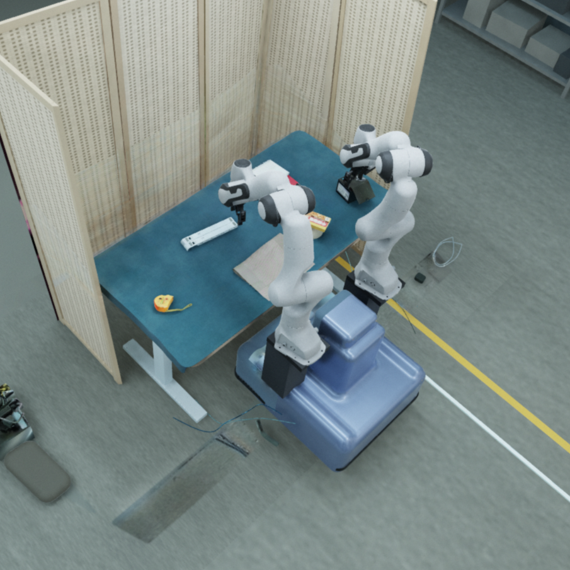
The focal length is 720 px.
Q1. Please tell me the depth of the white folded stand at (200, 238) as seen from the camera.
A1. 3.29m

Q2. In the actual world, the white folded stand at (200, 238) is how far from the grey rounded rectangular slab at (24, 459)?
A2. 1.28m

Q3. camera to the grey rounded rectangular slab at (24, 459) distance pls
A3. 3.28m

